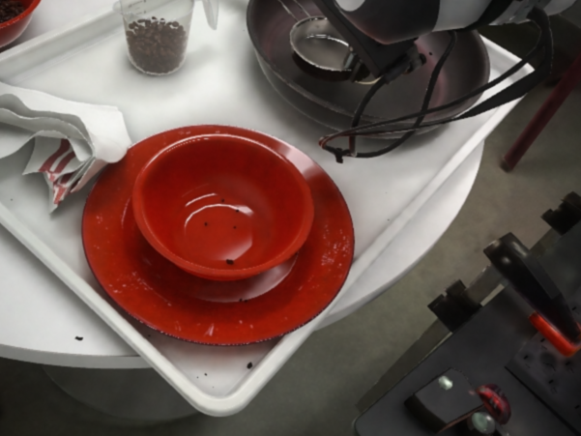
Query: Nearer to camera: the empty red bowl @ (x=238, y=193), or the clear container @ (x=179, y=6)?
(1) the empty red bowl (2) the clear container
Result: (1)
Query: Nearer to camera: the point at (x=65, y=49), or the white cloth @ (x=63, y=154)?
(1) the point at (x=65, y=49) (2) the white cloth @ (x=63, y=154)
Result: (2)
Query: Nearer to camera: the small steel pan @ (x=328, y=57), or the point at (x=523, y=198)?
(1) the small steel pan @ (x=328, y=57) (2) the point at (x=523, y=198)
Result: (1)
